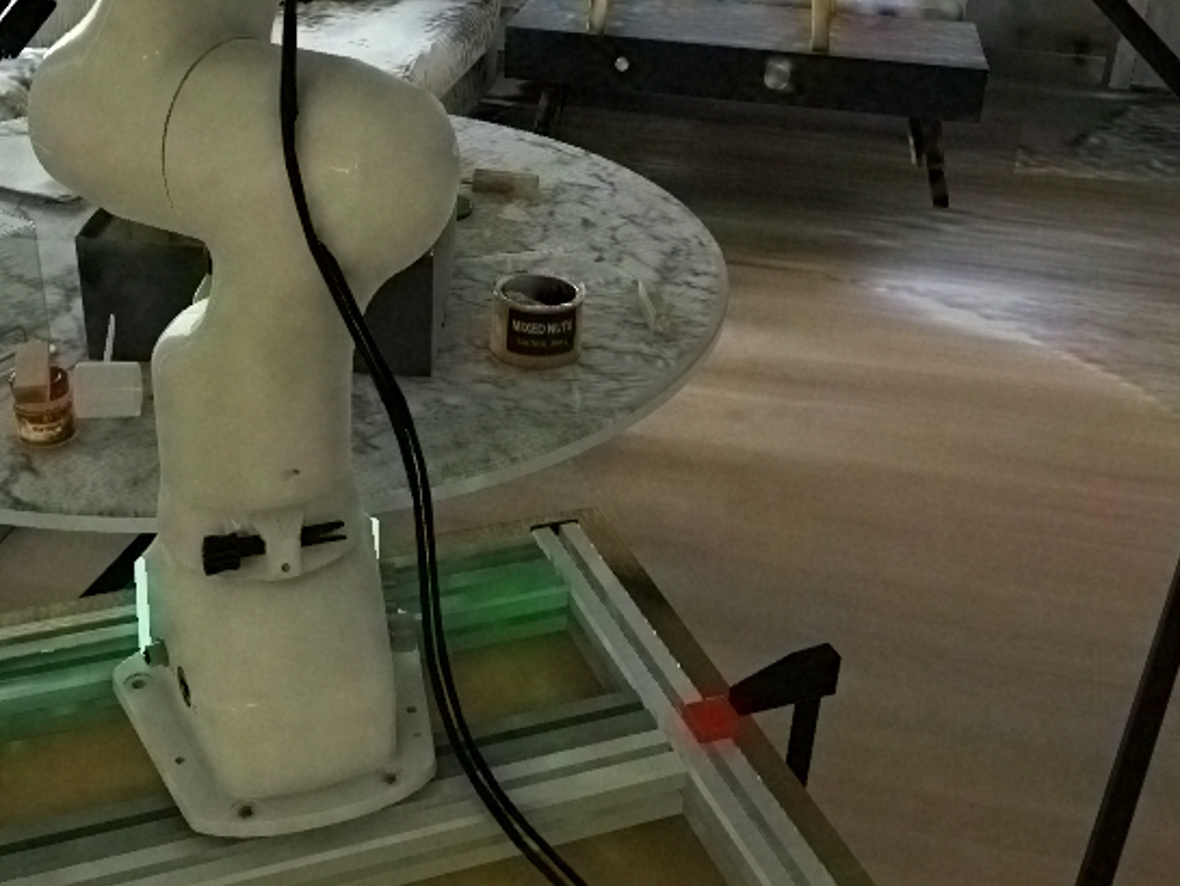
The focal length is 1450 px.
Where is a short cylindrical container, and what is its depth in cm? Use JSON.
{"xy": [538, 341], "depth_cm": 128.6}
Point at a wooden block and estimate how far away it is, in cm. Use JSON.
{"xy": [37, 358], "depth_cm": 113.0}
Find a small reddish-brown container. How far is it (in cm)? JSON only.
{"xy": [40, 423], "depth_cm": 113.0}
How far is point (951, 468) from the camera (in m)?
2.642
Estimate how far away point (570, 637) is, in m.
1.000
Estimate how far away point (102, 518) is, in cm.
106.9
